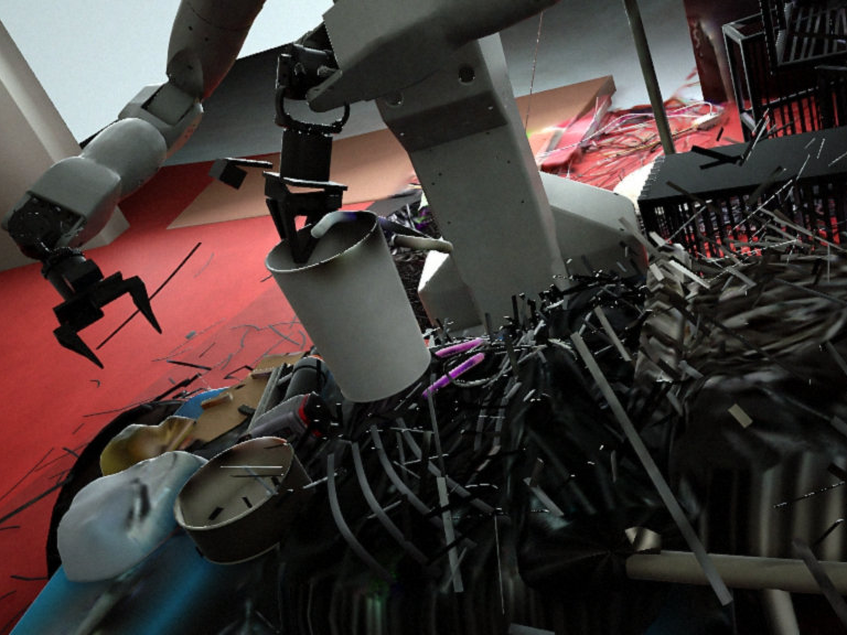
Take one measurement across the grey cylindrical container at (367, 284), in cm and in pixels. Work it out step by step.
True span ≈ 21.7 cm
Edge pixels: (332, 212), (426, 368)
Span in pixels = √((426 - 332)² + (368 - 212)²) = 182 px
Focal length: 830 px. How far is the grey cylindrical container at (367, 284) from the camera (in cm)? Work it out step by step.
Depth = focal length · true span / span in pixels = 830 · 21.7 / 182 = 99.0 cm
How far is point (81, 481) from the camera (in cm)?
127.9
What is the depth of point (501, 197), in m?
1.427
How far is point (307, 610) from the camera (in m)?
0.787
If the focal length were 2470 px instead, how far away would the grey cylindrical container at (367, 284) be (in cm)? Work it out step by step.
Depth = focal length · true span / span in pixels = 2470 · 21.7 / 182 = 294.5 cm
